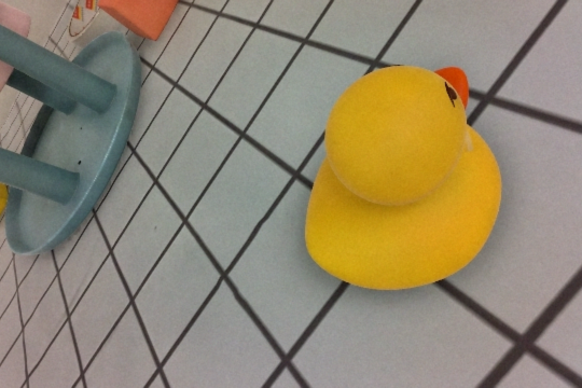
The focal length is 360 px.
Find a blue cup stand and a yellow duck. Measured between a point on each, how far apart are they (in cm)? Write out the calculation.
Blue cup stand: at (87, 114), depth: about 27.7 cm
Yellow duck: at (439, 175), depth: about 6.8 cm
Difference across the image: about 17.9 cm
Depth difference = 27.7 - 6.8 = 20.9 cm
Distance = sqrt(difference across the image^2 + depth difference^2) = sqrt(17.9^2 + 20.9^2) = 27.5 cm
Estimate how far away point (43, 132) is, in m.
0.34
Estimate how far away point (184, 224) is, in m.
0.16
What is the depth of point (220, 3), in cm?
20.6
